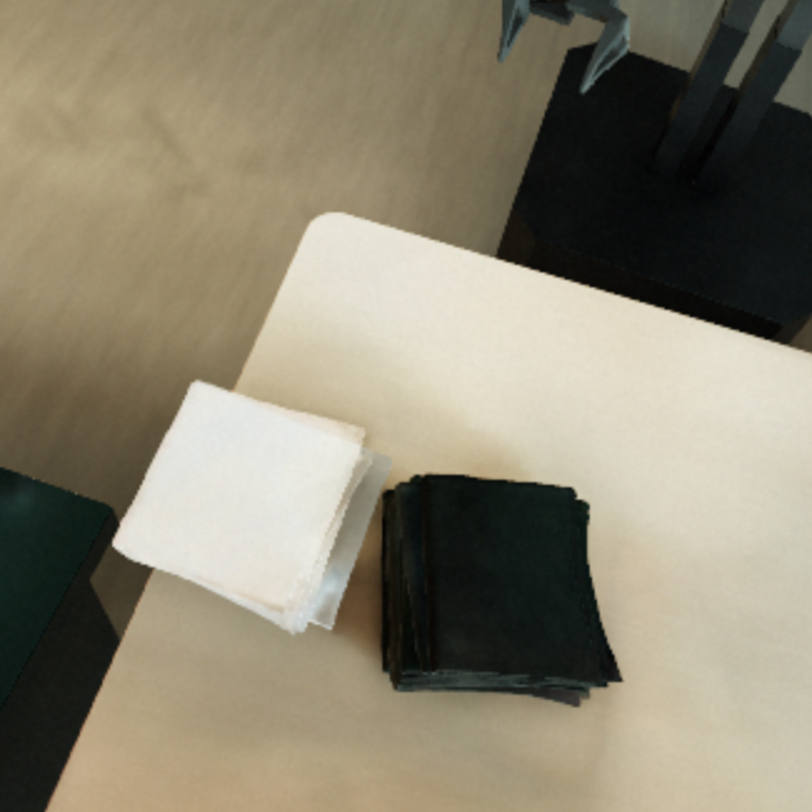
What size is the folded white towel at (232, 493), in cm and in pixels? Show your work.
True span ≈ 14.9 cm
Edges: (155, 455), (327, 541)
Span in pixels = √((327 - 155)² + (541 - 455)²) = 192 px
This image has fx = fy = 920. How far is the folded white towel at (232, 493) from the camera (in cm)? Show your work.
Distance from the camera = focal length · true span / span in pixels = 920 · 14.9 / 192 = 71.4 cm
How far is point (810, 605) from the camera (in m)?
0.86
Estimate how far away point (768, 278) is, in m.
1.75
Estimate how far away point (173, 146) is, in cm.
197.0
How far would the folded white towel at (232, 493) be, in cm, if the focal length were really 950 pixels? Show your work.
Distance from the camera = focal length · true span / span in pixels = 950 · 14.9 / 192 = 73.7 cm
